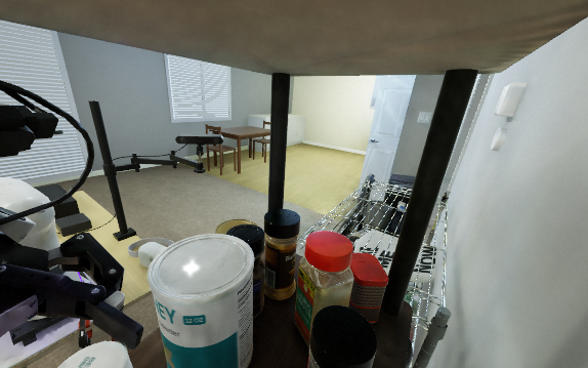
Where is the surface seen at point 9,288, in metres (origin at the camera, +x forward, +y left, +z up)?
(0.137, 0.189, -0.070)

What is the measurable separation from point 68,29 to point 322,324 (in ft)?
0.988

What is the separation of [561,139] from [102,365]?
1.954ft

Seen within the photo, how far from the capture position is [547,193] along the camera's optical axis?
0.357m

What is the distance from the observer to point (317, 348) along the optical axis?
0.184 metres

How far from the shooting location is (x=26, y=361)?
53.5cm

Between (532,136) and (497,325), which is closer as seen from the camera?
(497,325)

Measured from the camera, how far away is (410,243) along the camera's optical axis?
311 millimetres

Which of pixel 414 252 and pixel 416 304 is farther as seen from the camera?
pixel 416 304

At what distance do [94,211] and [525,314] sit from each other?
1.739m

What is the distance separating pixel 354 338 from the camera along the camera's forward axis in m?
0.189

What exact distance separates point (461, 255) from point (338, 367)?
71.8 centimetres

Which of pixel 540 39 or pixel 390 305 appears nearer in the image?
pixel 540 39

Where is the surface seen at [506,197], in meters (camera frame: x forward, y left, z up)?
(0.512, -0.448, -0.033)

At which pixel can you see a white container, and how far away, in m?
(193, 337), 0.198 m

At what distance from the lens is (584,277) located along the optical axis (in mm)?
237

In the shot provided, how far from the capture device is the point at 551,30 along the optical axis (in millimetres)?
124

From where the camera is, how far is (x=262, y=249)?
0.301 m
